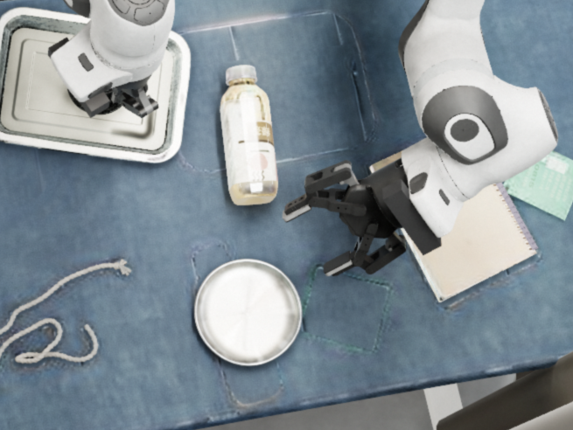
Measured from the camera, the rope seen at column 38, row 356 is 2.2 m away.
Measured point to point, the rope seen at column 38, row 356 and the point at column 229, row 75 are 0.4 m apart.
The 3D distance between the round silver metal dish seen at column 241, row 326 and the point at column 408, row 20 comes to 0.5 m.
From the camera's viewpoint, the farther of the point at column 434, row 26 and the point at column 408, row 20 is the point at column 408, row 20.
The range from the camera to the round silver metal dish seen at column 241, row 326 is 2.3 m.
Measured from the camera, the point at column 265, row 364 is 2.3 m away.
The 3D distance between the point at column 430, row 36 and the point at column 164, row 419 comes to 0.6 m.
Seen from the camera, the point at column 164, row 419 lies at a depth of 2.2 m.
